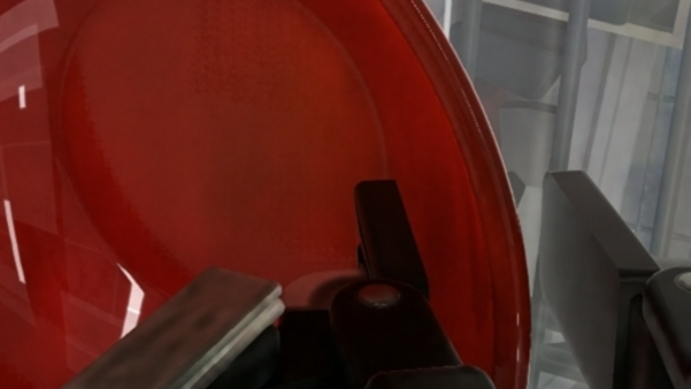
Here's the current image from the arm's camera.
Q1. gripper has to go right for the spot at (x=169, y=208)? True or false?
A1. false

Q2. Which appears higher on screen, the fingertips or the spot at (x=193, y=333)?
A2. the fingertips

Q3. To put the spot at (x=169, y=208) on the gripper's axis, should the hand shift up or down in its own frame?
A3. down

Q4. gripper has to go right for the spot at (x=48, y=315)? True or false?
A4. false

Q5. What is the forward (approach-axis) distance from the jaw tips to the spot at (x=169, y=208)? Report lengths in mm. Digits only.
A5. 55

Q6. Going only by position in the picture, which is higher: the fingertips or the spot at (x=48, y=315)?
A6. the fingertips

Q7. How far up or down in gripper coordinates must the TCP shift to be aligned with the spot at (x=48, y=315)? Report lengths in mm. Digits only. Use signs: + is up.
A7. -48

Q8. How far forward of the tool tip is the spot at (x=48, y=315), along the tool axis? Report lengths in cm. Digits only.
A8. 5.5

